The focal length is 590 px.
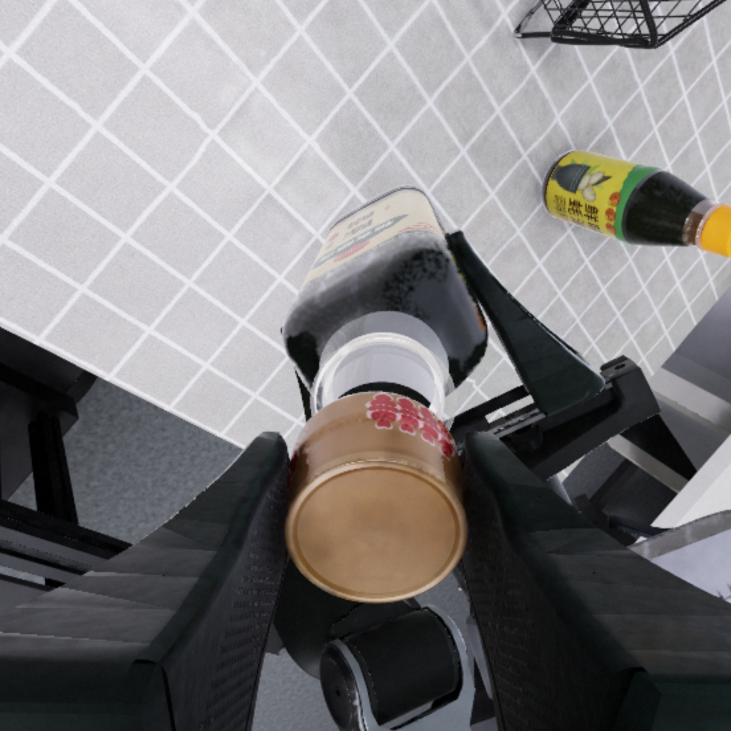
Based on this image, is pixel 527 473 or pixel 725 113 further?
pixel 725 113

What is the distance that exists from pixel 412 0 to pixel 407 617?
42.5 centimetres

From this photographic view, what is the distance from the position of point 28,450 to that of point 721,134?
0.973 meters

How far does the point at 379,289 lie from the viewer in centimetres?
16.9

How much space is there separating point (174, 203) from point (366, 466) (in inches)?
11.60

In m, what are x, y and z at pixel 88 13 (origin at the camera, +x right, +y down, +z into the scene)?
(-0.135, -0.171, 0.284)

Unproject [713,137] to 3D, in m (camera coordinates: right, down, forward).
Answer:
(0.332, -0.218, 0.563)

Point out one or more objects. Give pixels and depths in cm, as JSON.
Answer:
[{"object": "tall dark seasoning bottle", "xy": [364, 306], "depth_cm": 16.6}, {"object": "black wire rack", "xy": [570, 17], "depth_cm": 37.0}]

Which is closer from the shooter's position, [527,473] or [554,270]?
[527,473]

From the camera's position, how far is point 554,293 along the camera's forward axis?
21.70 inches

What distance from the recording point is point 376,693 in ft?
1.314

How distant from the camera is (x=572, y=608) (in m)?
0.061

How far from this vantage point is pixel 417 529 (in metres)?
0.102

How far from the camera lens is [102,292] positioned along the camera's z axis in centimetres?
34.8

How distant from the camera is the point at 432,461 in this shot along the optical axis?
3.95 inches

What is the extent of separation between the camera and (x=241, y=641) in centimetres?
8.3

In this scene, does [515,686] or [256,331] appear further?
[256,331]

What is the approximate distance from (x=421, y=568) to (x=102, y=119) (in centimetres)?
29.9
